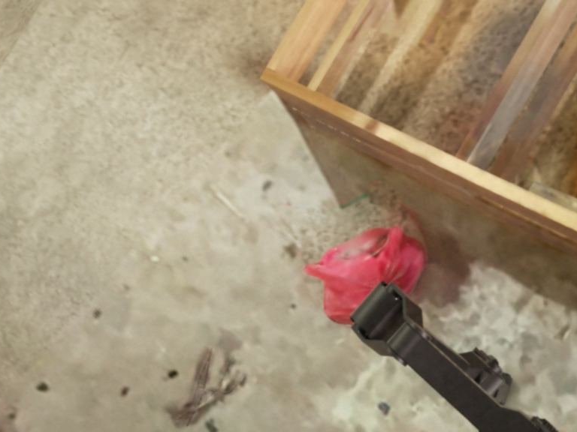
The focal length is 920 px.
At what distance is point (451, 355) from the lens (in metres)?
1.318

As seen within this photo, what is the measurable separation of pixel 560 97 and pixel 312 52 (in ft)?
1.512

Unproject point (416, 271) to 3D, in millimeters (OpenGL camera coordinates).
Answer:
(223, -97, -1608)

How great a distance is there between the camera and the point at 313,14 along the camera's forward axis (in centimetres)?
170.5

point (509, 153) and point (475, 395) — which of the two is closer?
point (475, 395)

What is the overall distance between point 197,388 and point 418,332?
2.440 feet

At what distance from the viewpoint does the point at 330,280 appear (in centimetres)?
158.9

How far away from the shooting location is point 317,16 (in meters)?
1.714

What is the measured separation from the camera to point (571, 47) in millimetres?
1570

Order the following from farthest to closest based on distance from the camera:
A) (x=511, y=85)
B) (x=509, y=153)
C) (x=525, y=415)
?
(x=509, y=153), (x=511, y=85), (x=525, y=415)

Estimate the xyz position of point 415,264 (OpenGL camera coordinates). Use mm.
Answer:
(219, -84, -1599)

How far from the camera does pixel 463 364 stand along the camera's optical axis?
1340 millimetres

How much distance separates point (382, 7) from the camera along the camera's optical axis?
1.852 m

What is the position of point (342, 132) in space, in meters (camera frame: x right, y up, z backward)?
(0.101, 0.157, -1.728)

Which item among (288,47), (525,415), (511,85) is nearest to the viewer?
(525,415)

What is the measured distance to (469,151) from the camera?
1444 mm

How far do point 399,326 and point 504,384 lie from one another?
32.0cm

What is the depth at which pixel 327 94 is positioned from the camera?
1.832 meters

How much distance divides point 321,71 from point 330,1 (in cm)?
14.4

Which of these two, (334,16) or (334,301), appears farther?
(334,16)

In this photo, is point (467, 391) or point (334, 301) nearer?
point (467, 391)

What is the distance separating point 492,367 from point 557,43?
1.763ft

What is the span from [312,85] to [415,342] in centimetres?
79.0
